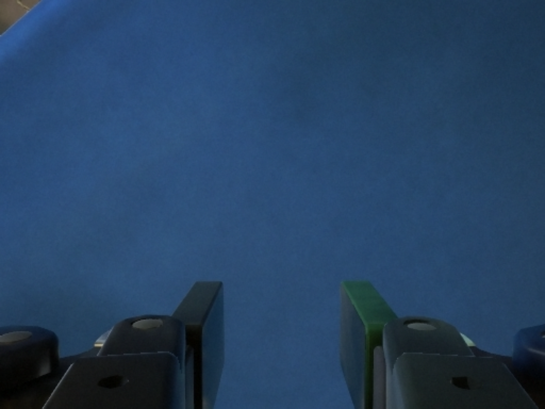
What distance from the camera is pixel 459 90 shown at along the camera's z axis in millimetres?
233

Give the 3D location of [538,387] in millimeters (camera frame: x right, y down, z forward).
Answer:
(37, 25, 66)

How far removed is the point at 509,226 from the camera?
239 millimetres

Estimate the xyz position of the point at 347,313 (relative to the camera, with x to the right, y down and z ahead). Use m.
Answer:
(0.017, 0.024, 0.107)

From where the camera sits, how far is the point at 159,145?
237 millimetres

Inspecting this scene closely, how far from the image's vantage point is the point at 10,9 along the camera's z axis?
3.732 ft

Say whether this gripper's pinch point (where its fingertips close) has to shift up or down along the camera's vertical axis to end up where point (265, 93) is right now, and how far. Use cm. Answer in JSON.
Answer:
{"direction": "up", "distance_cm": 8.4}

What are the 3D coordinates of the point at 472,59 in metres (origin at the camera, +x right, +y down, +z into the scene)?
(0.096, -0.070, 0.232)

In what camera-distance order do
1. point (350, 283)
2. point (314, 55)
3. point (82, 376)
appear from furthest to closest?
point (314, 55) > point (350, 283) > point (82, 376)

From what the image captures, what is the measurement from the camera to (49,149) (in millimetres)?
238

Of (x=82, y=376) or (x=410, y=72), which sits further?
(x=410, y=72)

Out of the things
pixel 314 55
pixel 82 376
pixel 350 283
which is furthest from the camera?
pixel 314 55

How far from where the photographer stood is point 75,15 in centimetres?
23.3

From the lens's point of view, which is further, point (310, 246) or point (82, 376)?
point (310, 246)

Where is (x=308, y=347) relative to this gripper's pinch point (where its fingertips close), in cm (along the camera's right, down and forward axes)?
(1.6, 4.4, 12.5)

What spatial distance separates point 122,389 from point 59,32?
0.233 m

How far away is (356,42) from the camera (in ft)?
0.760

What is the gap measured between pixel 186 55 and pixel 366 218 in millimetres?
119

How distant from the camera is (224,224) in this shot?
0.240m

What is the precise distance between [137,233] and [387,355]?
0.637 ft

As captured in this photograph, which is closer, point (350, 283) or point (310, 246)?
point (350, 283)

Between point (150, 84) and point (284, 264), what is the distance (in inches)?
4.35

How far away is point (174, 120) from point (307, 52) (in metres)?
0.073

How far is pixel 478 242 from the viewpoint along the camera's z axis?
0.240 m

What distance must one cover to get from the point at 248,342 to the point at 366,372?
169 millimetres

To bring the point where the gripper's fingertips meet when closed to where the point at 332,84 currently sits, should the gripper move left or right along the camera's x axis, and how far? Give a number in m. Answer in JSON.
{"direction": "right", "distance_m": 0.027}

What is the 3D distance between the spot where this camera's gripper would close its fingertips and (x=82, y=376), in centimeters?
7.8
